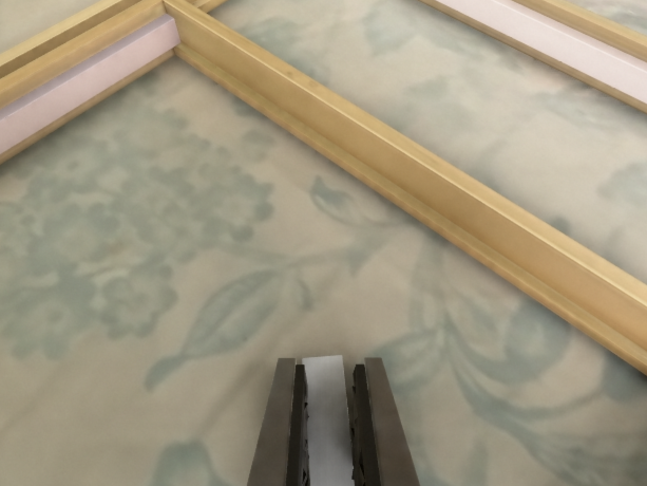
Q: From the camera, how far is the spot at (213, 201)?
A: ~156 mm.
Q: Check whether the spot at (212, 71) lies at a greater depth than the spot at (354, 336).
A: Yep.
Q: Check whether the distance from the camera to the spot at (250, 232) is below 66 mm.
A: Nope.
